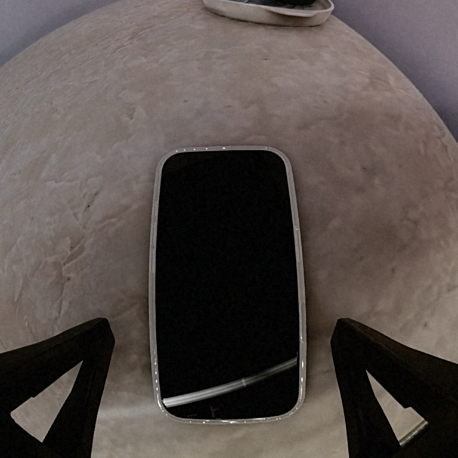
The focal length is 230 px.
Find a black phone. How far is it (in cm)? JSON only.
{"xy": [253, 345], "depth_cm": 9.9}
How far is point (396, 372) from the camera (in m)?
0.041
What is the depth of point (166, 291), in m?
0.105
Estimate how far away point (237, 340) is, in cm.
10.0
